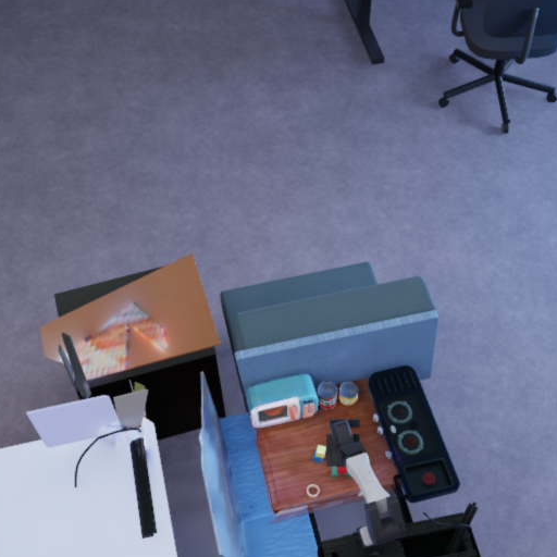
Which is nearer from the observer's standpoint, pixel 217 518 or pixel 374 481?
pixel 374 481

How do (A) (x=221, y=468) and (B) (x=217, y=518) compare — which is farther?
(A) (x=221, y=468)

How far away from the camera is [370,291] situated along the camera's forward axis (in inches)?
113.19

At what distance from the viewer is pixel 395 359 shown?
296.8 centimetres

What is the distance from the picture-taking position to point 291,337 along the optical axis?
109.34 inches

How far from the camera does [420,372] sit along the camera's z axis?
3.096 metres

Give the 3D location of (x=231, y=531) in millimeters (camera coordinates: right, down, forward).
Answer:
(-155, 828, 2791)

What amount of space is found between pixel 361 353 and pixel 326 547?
2.098ft

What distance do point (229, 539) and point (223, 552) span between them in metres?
0.135

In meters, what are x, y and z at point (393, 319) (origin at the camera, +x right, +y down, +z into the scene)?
(0.372, 0.133, 2.795)

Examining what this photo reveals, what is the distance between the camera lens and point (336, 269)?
11.908 ft

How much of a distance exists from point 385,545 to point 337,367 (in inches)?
24.13

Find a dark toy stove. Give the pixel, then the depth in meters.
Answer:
[385,386], 2.954 meters

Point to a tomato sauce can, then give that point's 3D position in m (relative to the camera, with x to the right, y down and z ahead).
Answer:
[323, 399], at (0.153, 0.411, 2.901)

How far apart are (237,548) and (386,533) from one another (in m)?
0.710

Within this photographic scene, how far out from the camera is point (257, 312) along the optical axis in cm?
283.6

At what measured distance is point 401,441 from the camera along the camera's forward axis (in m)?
2.839

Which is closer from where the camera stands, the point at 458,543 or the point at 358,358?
the point at 458,543

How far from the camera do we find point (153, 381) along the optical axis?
3242 millimetres
